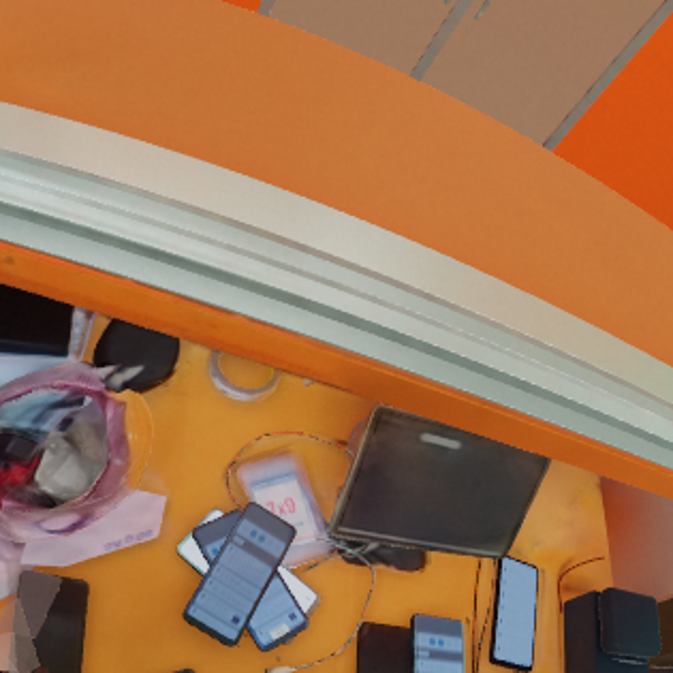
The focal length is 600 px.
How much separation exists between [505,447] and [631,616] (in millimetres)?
325

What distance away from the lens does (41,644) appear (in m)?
0.498

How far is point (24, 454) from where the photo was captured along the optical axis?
0.548 meters

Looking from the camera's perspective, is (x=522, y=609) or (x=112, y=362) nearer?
(x=112, y=362)

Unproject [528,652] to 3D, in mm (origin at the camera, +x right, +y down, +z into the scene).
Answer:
(264, 431, 709)

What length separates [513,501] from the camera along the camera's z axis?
0.719 metres

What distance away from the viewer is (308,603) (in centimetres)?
64.3

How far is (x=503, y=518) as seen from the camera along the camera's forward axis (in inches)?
28.40

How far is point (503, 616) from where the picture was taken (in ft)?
2.395

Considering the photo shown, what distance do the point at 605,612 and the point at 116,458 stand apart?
662mm

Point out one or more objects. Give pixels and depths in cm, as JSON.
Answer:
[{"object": "pink plastic bag", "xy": [103, 436], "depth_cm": 60.6}, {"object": "lit phone", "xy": [244, 577], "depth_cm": 61.5}]

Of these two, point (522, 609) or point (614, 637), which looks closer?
point (614, 637)

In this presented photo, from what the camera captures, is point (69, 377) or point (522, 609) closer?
point (69, 377)

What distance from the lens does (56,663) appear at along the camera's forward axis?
1.616 ft

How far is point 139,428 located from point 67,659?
25.3cm

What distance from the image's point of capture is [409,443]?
2.166 feet

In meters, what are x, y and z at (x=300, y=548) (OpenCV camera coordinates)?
(-0.045, 0.248, 0.673)

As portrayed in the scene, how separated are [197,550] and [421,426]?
11.48 inches
